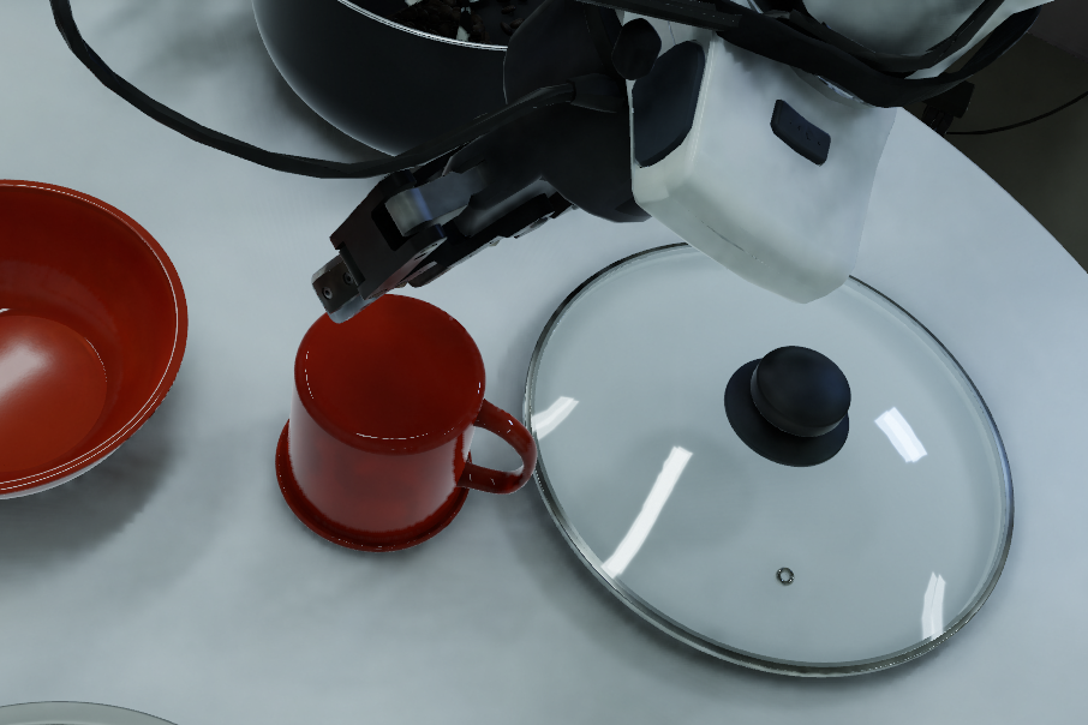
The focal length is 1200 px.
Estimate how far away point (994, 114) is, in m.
1.909
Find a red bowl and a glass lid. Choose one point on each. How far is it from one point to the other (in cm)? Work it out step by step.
Red bowl: at (88, 301), depth ~ 57.6 cm
Glass lid: at (671, 474), depth ~ 55.3 cm
Difference across the image ~ 28.7 cm
Depth difference = 57.6 - 55.3 = 2.3 cm
Total distance = sqrt(difference across the image**2 + depth difference**2) = sqrt(28.7**2 + 2.3**2) = 28.8 cm
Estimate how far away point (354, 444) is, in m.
0.476
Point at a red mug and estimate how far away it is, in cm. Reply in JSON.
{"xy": [374, 439], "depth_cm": 47.5}
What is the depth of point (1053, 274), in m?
0.701
